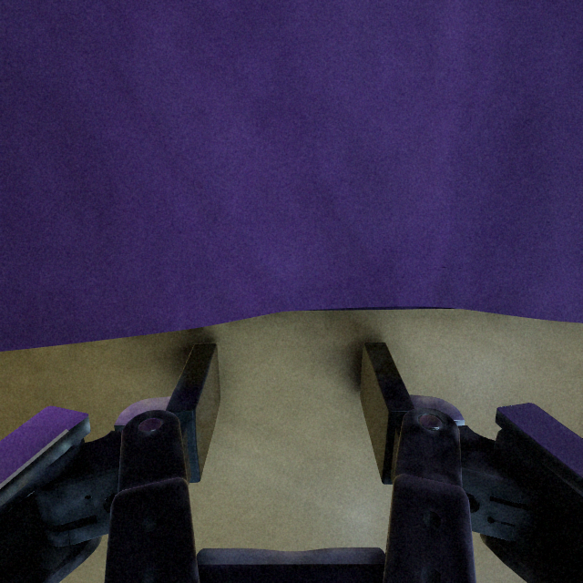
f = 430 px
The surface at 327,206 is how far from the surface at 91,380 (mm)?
94 millimeters
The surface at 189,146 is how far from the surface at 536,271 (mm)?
94 millimeters
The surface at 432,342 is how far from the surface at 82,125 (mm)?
113 millimeters
